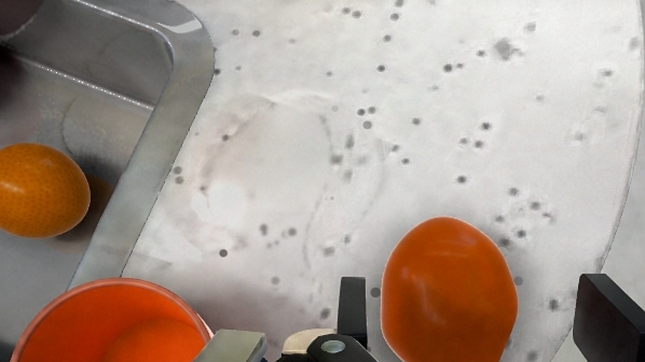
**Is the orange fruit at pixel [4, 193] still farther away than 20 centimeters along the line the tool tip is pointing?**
Nope.

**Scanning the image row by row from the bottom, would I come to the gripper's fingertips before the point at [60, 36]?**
Yep.

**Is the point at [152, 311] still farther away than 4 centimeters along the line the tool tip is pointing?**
Nope.

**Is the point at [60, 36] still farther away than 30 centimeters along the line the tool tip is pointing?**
Nope.

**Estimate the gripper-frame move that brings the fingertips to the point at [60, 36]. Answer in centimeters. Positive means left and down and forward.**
16.1, -6.7, 13.1

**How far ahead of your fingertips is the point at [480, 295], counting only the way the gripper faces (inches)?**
0.5

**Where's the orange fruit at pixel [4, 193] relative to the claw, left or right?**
left

